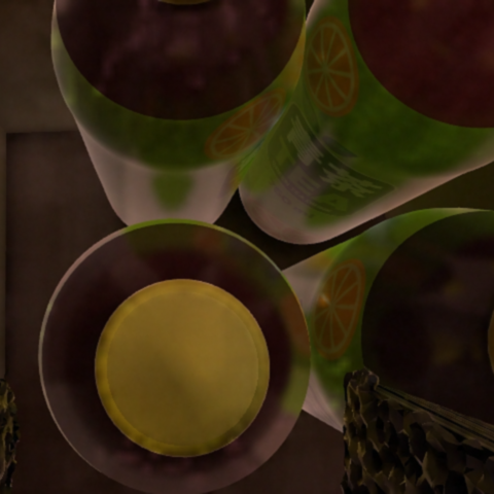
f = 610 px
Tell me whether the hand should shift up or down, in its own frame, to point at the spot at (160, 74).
Up
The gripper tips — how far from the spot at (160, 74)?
About 0.079m
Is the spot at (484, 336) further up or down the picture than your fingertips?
Up
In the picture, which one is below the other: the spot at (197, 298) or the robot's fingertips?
The robot's fingertips
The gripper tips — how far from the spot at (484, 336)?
About 0.067m
